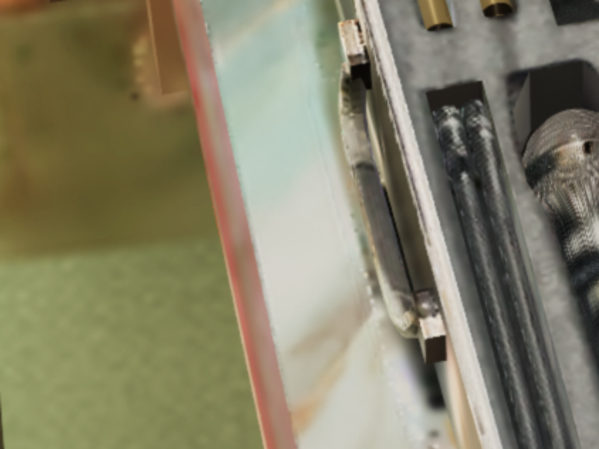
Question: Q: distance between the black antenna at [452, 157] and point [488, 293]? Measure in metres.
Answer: 0.07 m

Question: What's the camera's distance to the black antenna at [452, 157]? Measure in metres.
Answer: 1.92 m

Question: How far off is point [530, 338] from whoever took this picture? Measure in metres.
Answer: 1.87 m

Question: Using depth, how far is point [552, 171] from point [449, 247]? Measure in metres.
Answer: 0.06 m

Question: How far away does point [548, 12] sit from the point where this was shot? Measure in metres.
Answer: 1.96 m

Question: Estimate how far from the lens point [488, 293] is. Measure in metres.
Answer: 1.89 m

